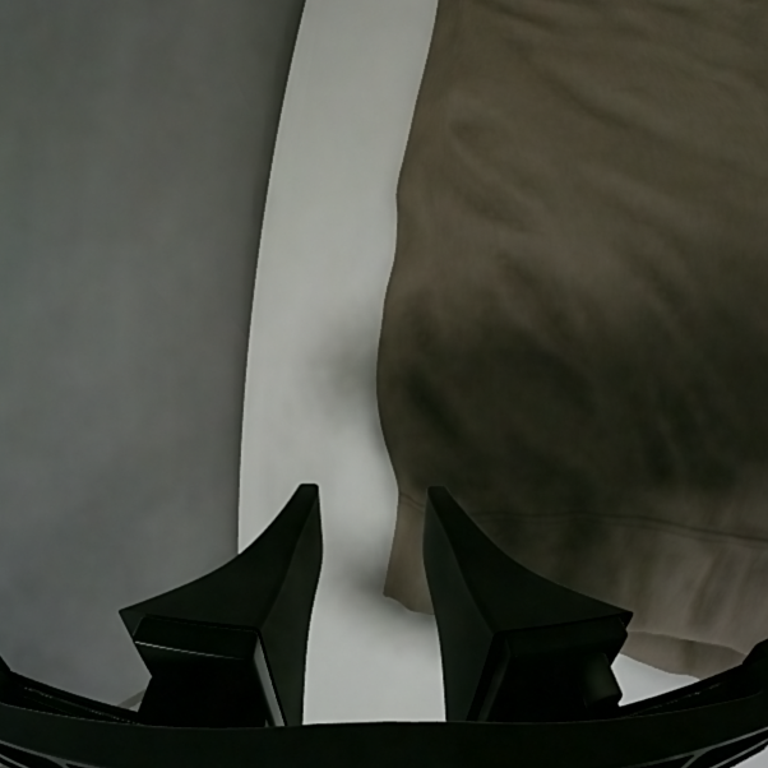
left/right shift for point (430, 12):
right 2.7 centimeters
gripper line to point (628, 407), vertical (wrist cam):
up 2.7 centimeters
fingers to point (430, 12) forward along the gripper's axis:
10.6 centimeters
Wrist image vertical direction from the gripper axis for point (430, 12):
up
